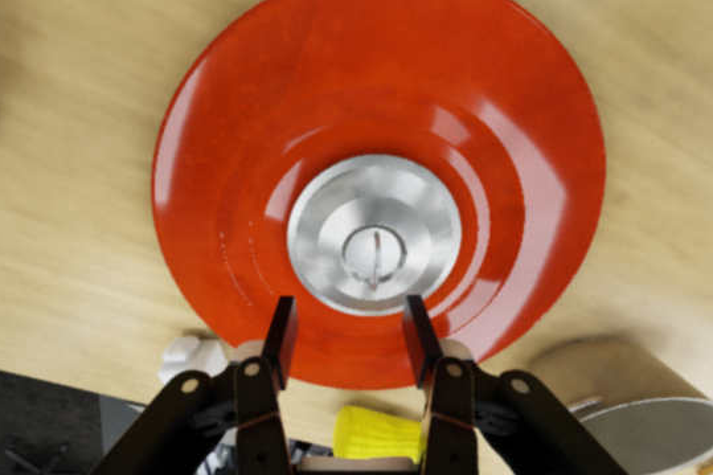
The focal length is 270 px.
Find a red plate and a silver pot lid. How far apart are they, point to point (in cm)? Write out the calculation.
Red plate: at (520, 132), depth ≈ 12.9 cm
Silver pot lid: at (360, 256), depth ≈ 16.9 cm
Gap in the image plane ≈ 9.6 cm
Depth gap = 16.9 - 12.9 = 4.0 cm
Distance = √(gap in the image plane² + depth gap²) = √(9.6² + 4.0²) = 10.4 cm
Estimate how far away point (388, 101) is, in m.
0.128
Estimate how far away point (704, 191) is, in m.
0.157
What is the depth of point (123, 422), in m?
0.482
